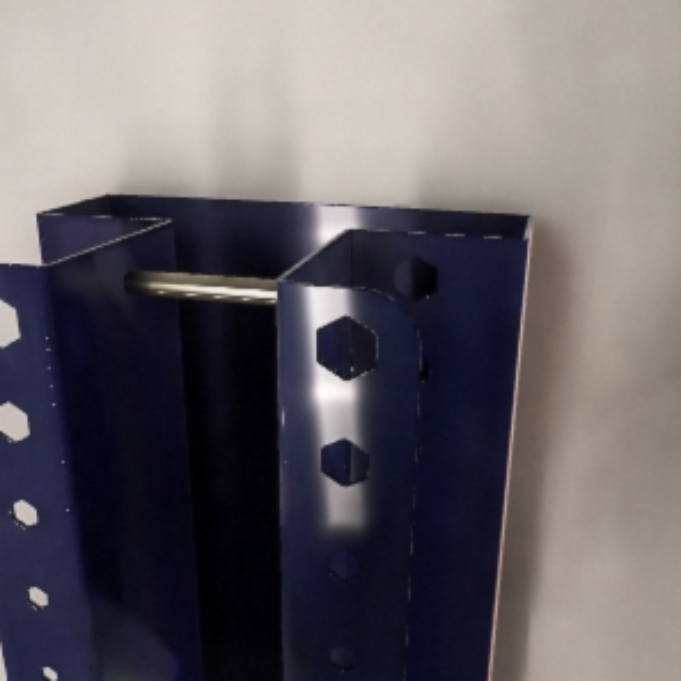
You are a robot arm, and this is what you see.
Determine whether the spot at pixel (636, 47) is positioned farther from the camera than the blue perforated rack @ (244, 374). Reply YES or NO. NO
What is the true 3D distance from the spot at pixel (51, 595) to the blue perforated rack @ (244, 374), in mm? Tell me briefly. From the spot at pixel (51, 595) to the blue perforated rack @ (244, 374) it is 83 mm.
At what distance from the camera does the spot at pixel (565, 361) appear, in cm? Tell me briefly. The spot at pixel (565, 361) has a depth from the camera of 19.3 cm.
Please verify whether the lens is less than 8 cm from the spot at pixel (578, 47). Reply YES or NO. NO
